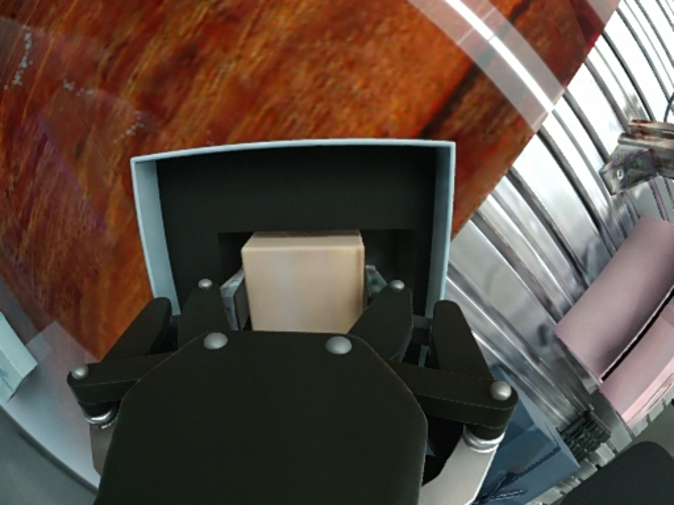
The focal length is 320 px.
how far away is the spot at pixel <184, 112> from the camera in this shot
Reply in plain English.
About 18.5 cm from the camera.

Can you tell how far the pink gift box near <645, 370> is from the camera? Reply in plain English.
Depth: 14.6 cm.

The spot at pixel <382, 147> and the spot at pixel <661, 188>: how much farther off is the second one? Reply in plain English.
5.3 cm, approximately.

